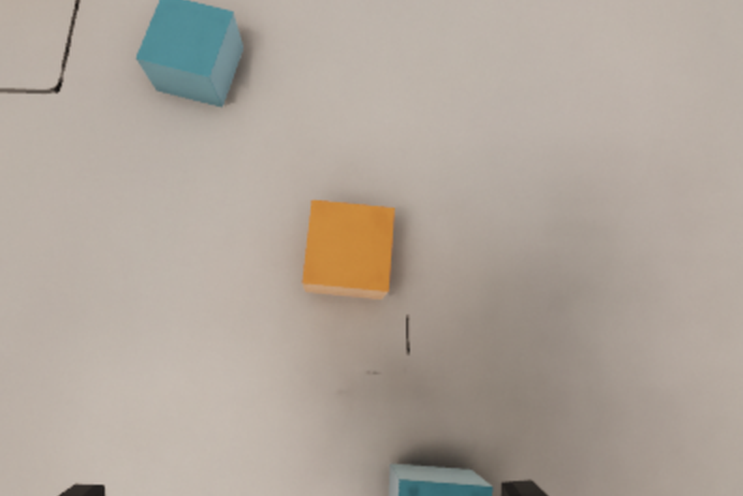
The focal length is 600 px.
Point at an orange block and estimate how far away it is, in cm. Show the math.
Location: (334, 259)
Edges: (344, 295), (353, 204)
Size in the image = sqrt((353 - 344)**2 + (295 - 204)**2) = 91 px
Real size ~ 4.5 cm
Depth = focal length * real size / size in the image = 600 * 4.5 / 91 = 29.7 cm
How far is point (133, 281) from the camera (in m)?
0.314
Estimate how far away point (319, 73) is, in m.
0.352
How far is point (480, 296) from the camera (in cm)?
31.6
